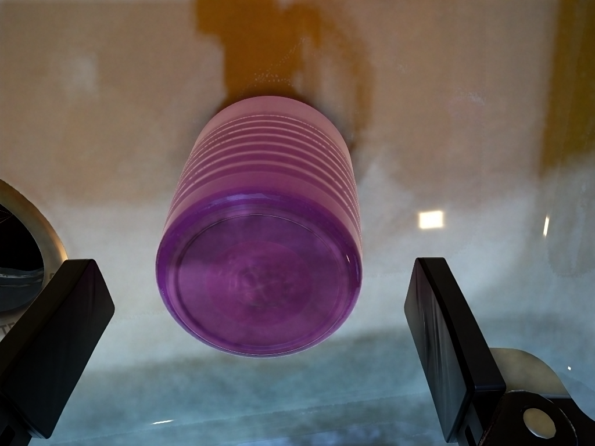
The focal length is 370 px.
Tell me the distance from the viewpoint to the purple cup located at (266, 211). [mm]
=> ~90 millimeters
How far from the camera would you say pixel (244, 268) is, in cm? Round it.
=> ~10 centimeters
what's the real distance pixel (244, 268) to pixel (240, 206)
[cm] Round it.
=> ~2 centimeters
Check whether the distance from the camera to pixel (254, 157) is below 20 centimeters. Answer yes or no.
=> Yes
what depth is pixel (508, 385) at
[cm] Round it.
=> ~7 centimeters
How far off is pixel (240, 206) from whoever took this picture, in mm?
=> ~89 millimeters
